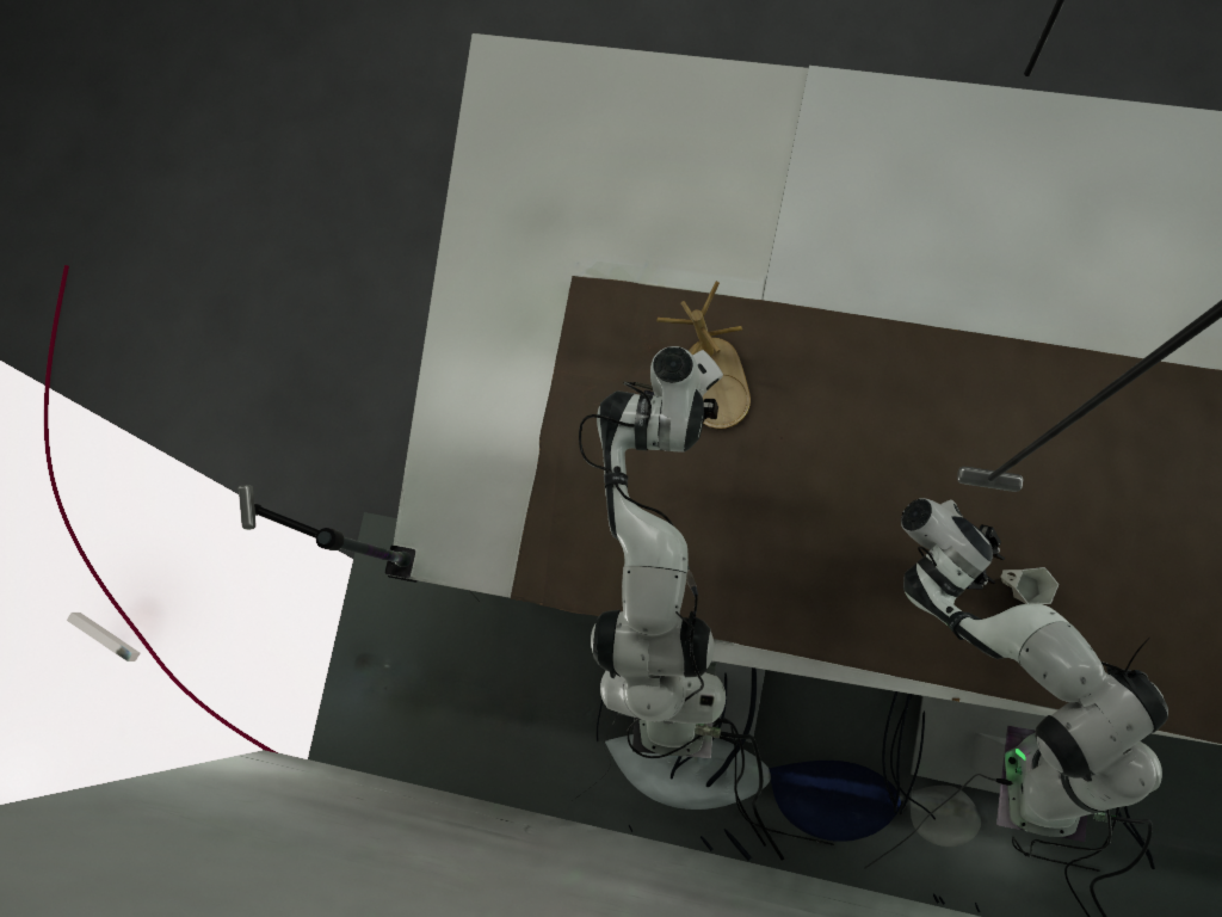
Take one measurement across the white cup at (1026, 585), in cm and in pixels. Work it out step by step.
Physical span ≈ 11.1 cm
Edges: (1008, 585), (1058, 585)
Span in pixels = 1058 − 1008 = 50 px
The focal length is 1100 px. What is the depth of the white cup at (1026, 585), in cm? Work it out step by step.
Distance from the camera = focal length × physical span / span in pixels = 1100 × 11.1 / 50 = 244.2 cm
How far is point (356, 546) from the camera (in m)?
2.272
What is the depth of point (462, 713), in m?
3.276
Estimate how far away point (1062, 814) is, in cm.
206.0
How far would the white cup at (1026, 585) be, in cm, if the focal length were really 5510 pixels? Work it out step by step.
Distance from the camera = focal length × physical span / span in pixels = 5510 × 11.1 / 50 = 1223.2 cm
